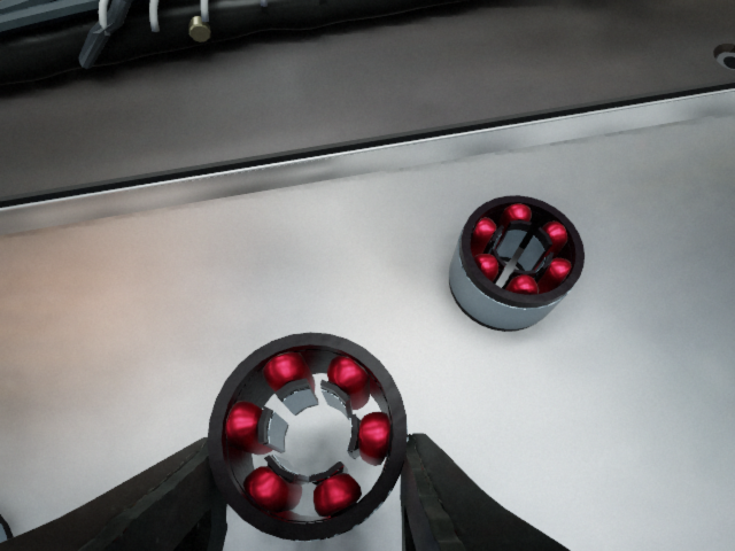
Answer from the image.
**Question:** Camera distance of the hose at pixel (90, 48)?
**Answer:** Approx. 164 mm.

**Question:** What's the distance from my viewpoint to the black rimmed cylinder at pixel (236, 481)?
**Answer:** Approx. 84 mm.

**Question:** Could you estimate how far the point at (167, 210) is from the camera?
**Answer:** Approx. 173 mm.

**Question:** From where this photo was taken, how far away is the point at (193, 509)?
**Answer:** Approx. 77 mm.

